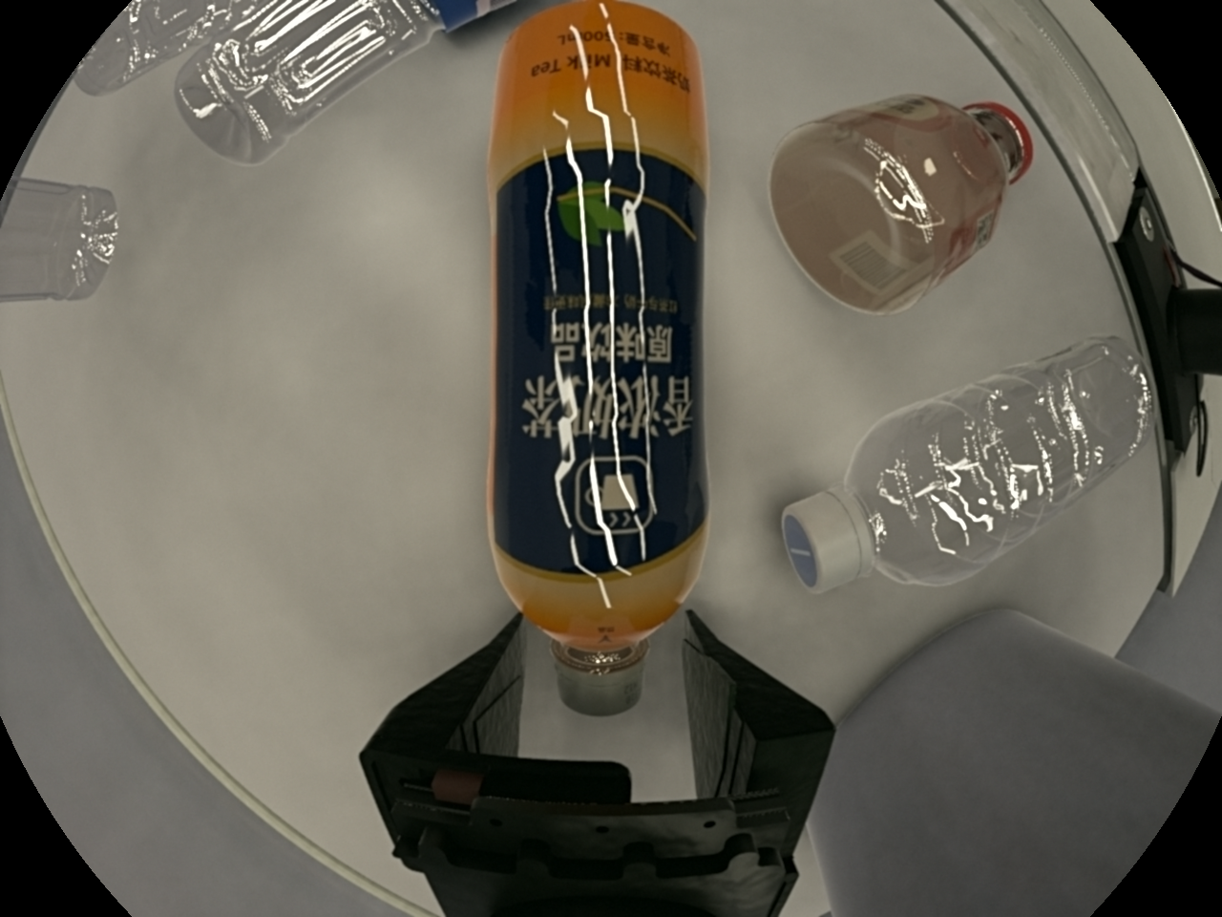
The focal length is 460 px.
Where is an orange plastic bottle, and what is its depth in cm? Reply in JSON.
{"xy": [616, 212], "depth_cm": 9.1}
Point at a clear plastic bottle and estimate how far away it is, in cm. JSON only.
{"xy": [995, 450], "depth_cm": 10.6}
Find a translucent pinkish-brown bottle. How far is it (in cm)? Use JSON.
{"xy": [882, 245], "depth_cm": 10.5}
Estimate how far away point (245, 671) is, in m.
0.180
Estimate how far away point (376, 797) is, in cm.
7.7
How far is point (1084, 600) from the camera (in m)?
0.191
